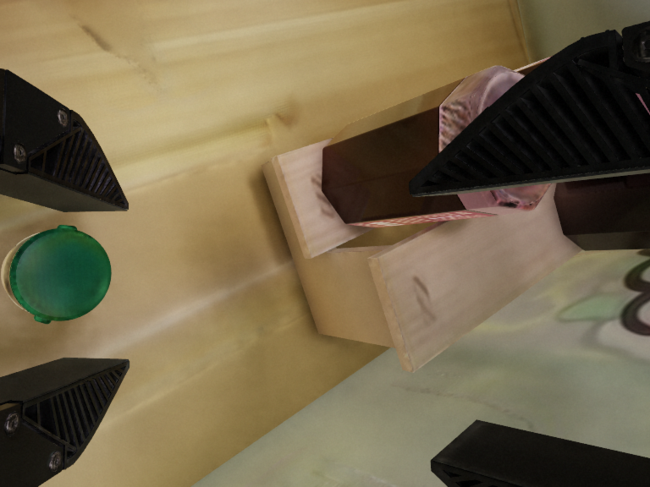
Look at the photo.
<question>Distance, the surface at (474, 216) to the dark jam jar located at (388, 137) (mm)? Answer in a sentence.</question>
<answer>A string stretched from the surface at (474, 216) to the dark jam jar located at (388, 137) would measure 62 millimetres.</answer>
<question>camera to the surface at (474, 216) distance pls
Answer in mm. Answer in a sentence.</question>
<answer>Seen from the camera, the surface at (474, 216) lies at a depth of 264 millimetres.</answer>
<question>Please compare the dark jam jar located at (388, 137) and the surface at (411, 187) and say which is nearer to the camera. Answer in a sentence.</question>
<answer>From the camera's viewpoint, the closer of the dark jam jar located at (388, 137) and the surface at (411, 187) is the surface at (411, 187).</answer>
